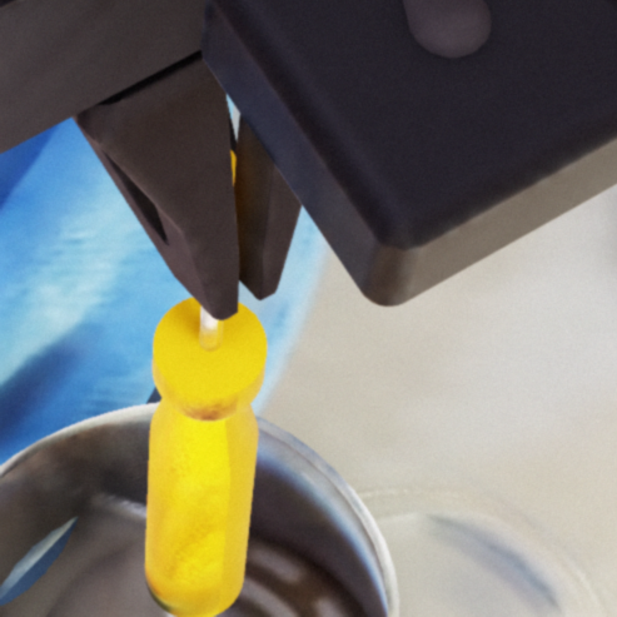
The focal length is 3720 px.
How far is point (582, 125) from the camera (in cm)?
42.2
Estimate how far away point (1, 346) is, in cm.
72.5
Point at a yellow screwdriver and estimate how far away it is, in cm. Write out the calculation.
Position in the image: (208, 542)
Edges: (149, 453), (255, 463)
Apparent size = √((255 - 149)² + (463 - 453)²) = 106 px
True size ≈ 1.8 cm
Distance = focal length × true size / apparent size = 3720 × 1.8 / 106 = 63.2 cm
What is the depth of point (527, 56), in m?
0.42
